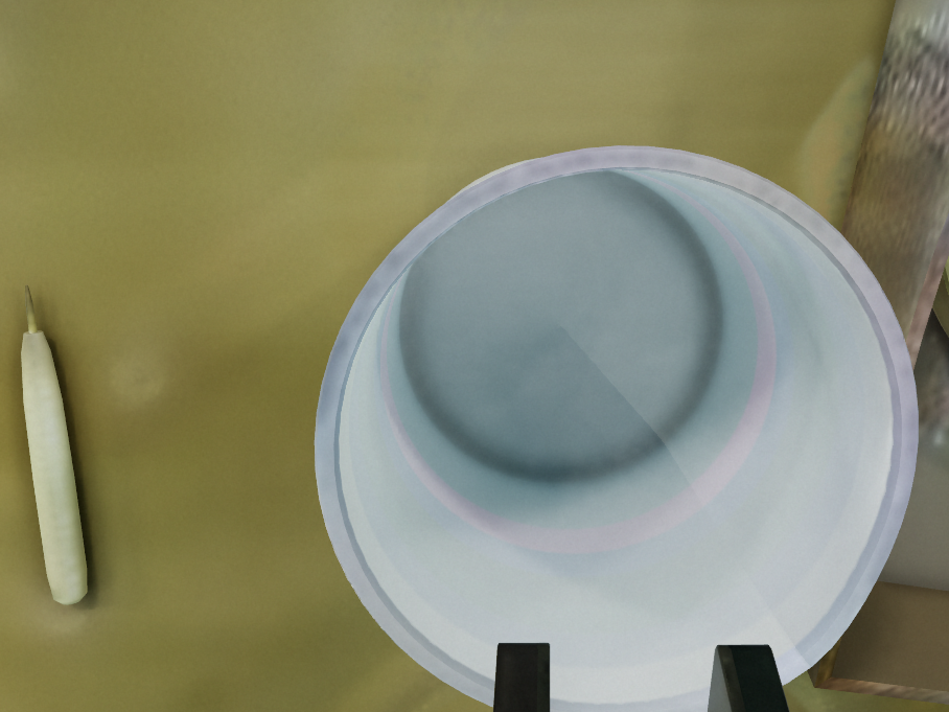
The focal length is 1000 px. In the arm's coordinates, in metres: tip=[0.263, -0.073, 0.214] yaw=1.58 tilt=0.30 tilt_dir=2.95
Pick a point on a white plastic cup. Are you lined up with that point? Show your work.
White plastic cup: at (726, 346)
Where the gripper would land: (536, 363)
Error right in the image ≈ 0.059 m
Error up in the image ≈ 0.007 m
Image right, in the arm's axes = (cos(yaw), sin(yaw)) = (cos(1.58), sin(1.58)) = (-0.009, 1.000)
Image up, in the arm's axes = (-sin(yaw), cos(yaw)) = (-1.000, -0.009)
Move = error right · image right + error up · image up = 0.059 · (-0.009, 1.000) + 0.007 · (-1.000, -0.009) = (-0.008, 0.059) m
Goal = tip + move = (0.263, -0.073) + (-0.008, 0.059) = (0.255, -0.014) m
Length of the move = √((-0.008)² + 0.059²) = 0.060 m
Lined up (within 0.02 m)? 0.060 ≥ 0.02, so no
